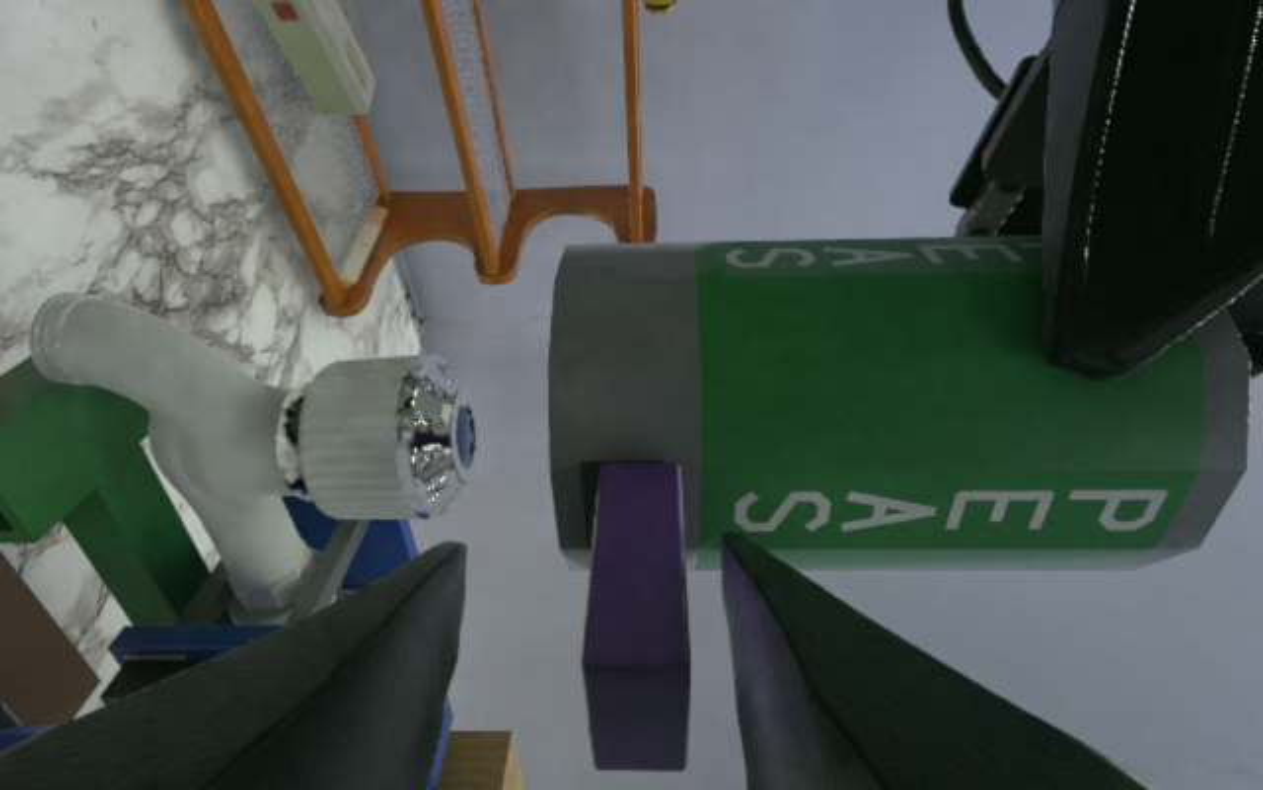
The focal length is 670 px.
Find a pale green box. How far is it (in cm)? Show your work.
Position in the image: (320, 40)
Opposite edges: (294, 67), (352, 32)
Size in the image = √((352 - 294)² + (67 - 32)²) = 68 px
Actual size ≈ 5.5 cm
Depth = focal length · actual size / size in the image = 670 · 5.5 / 68 = 54.2 cm
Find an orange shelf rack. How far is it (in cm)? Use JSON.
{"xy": [320, 162], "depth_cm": 57.6}
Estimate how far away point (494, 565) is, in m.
0.661
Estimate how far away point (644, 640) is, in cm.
8.7
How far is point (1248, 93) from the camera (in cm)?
13.0
